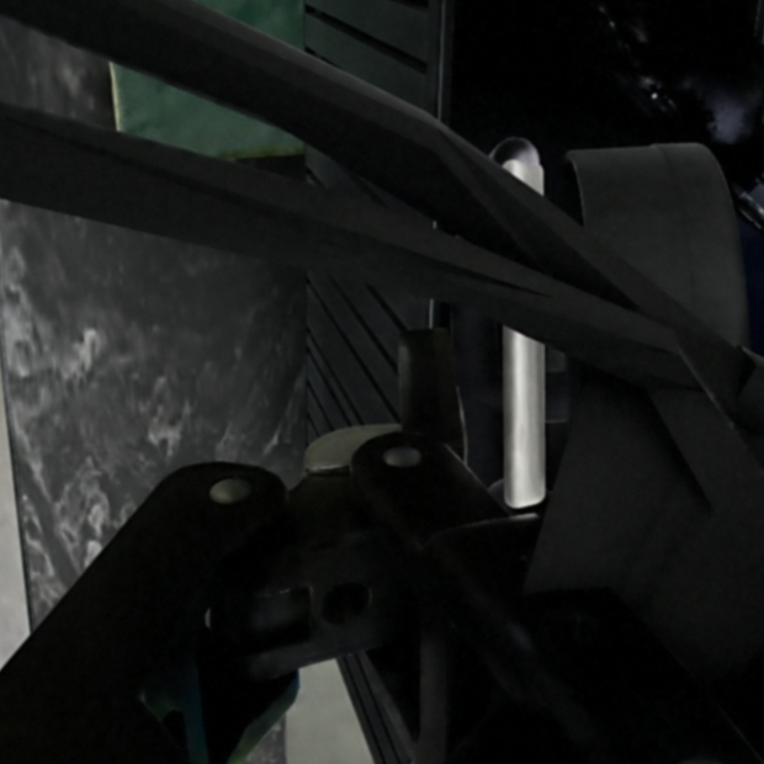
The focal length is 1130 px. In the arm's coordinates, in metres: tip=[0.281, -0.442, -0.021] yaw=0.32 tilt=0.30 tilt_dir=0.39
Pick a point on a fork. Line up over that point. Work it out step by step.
Fork: pixel (695, 96)
Going straight down, the gripper lands at: (494, 281)
Error right in the picture ~ 0.033 m
Error up in the picture ~ 0.035 m
Picture right, in the arm's axes = (cos(yaw), sin(yaw)) = (cos(0.32), sin(0.32)) = (0.949, 0.315)
Picture up, in the arm's axes = (-sin(yaw), cos(yaw)) = (-0.315, 0.949)
Move = error right * picture right + error up * picture up = 0.033 * (0.949, 0.315) + 0.035 * (-0.315, 0.949) = (0.020, 0.044) m
New position = tip + move = (0.281, -0.442) + (0.020, 0.044) = (0.301, -0.398) m
Distance to move = sqrt(0.020**2 + 0.044**2) = 0.048 m
Lined up before moving (within 0.02 m)? 0.048 >= 0.02, so no
